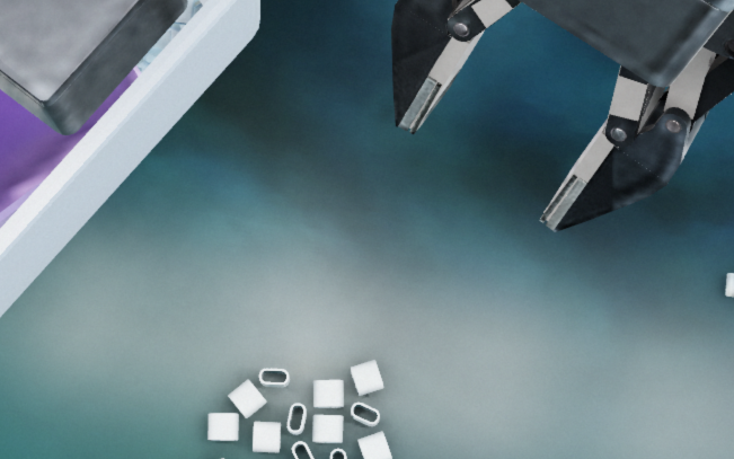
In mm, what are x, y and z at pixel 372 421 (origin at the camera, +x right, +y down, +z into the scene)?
(2, 68, 756)

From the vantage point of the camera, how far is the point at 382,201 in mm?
769

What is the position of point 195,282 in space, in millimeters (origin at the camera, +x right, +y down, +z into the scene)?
(-62, 19, 764)

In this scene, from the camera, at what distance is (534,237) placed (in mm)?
767

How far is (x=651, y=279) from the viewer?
0.77 metres

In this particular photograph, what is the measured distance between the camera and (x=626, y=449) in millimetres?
755

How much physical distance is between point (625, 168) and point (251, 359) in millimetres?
235

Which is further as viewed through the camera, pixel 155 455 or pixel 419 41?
pixel 155 455

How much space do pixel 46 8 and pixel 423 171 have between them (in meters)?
0.30

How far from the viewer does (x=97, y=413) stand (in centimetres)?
75.6

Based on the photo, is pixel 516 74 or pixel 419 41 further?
pixel 516 74

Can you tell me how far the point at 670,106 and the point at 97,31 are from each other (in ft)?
0.51

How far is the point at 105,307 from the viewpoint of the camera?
0.76m

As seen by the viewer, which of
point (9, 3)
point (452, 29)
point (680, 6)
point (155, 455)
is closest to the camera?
point (680, 6)

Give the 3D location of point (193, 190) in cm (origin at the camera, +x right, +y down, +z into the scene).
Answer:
(-6.3, -1.4, 77.0)

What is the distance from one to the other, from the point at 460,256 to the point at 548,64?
0.08 metres

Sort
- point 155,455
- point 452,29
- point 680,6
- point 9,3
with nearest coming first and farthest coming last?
point 680,6 < point 9,3 < point 452,29 < point 155,455

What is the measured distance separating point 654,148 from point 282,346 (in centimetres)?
24.0

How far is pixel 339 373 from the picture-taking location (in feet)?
2.49

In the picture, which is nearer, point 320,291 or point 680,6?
point 680,6

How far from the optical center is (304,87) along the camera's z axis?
0.78 metres

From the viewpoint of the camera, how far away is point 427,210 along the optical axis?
76.9 centimetres

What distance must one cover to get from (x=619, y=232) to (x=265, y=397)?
141mm
